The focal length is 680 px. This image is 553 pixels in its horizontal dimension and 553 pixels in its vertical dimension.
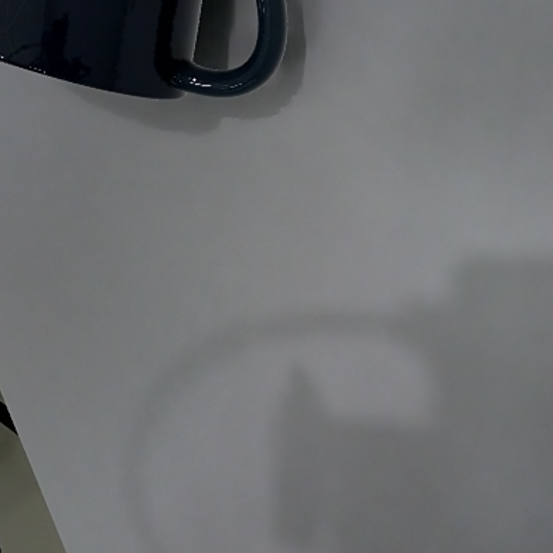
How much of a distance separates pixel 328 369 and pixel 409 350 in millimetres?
36

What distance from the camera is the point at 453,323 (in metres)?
0.238

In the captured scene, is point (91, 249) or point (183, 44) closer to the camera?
point (183, 44)

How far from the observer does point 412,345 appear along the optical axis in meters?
0.248

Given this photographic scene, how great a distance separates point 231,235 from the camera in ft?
0.887

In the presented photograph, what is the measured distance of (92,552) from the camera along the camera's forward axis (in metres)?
0.377

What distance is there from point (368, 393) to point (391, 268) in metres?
0.053

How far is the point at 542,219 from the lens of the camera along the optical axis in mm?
211

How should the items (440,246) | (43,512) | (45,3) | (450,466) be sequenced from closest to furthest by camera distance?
1. (45,3)
2. (440,246)
3. (450,466)
4. (43,512)

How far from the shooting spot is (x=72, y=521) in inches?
14.82

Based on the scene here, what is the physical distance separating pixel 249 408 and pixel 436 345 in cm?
9.1

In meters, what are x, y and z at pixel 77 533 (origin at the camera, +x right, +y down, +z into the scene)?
(-0.103, 0.133, 0.378)

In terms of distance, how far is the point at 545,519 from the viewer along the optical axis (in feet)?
0.806

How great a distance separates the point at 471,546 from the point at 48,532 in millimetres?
1654

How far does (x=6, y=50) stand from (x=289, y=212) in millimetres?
110

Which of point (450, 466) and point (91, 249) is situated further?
point (91, 249)

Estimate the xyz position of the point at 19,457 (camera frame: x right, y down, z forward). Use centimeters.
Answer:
(-59.1, 41.6, 168.1)

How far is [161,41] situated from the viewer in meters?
0.201

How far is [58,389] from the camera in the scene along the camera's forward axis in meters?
0.348

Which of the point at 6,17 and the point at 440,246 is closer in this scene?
the point at 6,17

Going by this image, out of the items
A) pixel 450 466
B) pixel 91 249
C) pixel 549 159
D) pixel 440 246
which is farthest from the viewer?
pixel 91 249

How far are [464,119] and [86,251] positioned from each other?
0.178 meters

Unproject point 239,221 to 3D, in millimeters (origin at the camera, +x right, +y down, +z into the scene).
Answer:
(-14, -22, 266)
